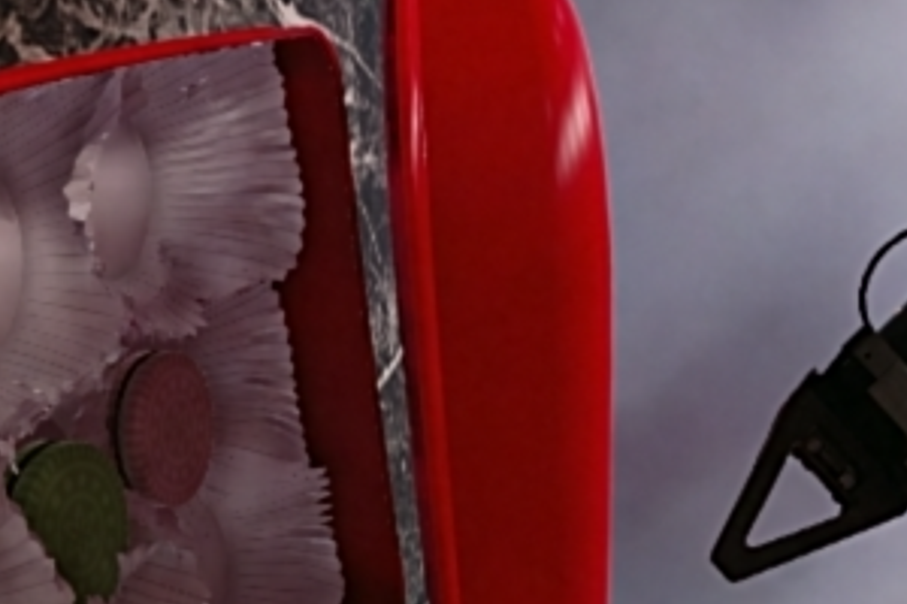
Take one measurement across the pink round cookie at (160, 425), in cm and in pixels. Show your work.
Physical size ≈ 3.9 cm
Opposite edges: (160, 351), (160, 507)
Size in pixels = 507 - 351 = 156 px
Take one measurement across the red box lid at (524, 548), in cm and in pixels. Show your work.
Physical size ≈ 1.4 cm
Opposite edges: (423, 556), (610, 543)
Size in pixels = √((610 - 423)² + (556 - 543)²) = 187 px
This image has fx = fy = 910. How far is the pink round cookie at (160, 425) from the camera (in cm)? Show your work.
Depth = focal length · physical size / size in pixels = 910 · 3.9 / 156 = 22.8 cm
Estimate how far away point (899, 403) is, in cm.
31.6
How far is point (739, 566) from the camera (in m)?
0.360
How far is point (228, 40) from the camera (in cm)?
15.3
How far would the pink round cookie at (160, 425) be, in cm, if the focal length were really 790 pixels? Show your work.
Depth = focal length · physical size / size in pixels = 790 · 3.9 / 156 = 19.8 cm
